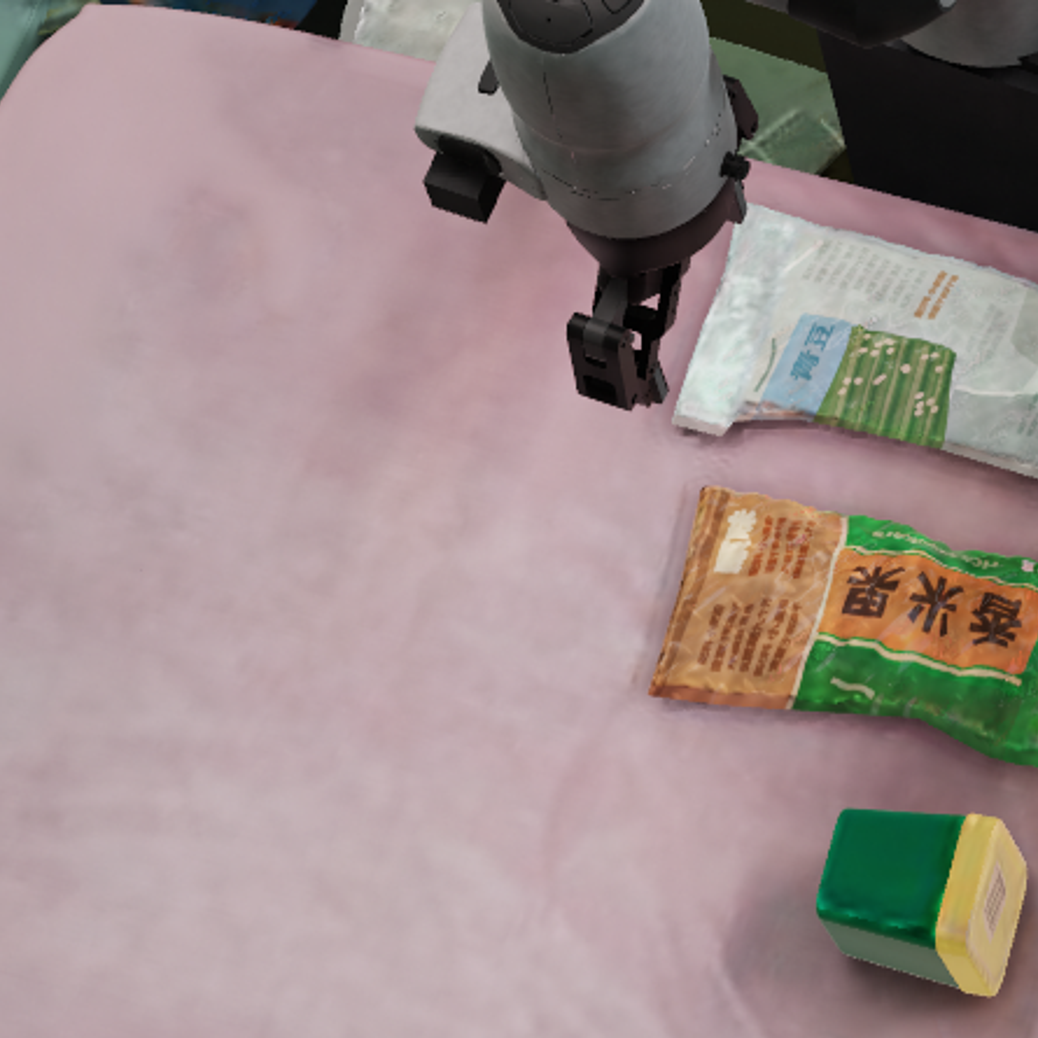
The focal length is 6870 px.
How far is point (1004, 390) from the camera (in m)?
3.313
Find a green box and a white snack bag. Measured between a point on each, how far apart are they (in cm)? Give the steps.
Green box: at (892, 899), depth ≈ 317.5 cm
White snack bag: at (847, 316), depth ≈ 332.5 cm
Gap in the image plane ≈ 27.9 cm
Depth gap = 332.5 - 317.5 = 15.0 cm
Straight-line distance = √(gap in the image plane² + depth gap²) = √(27.9² + 15.0²) = 31.7 cm
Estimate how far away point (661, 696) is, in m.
3.296
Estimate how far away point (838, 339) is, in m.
3.322
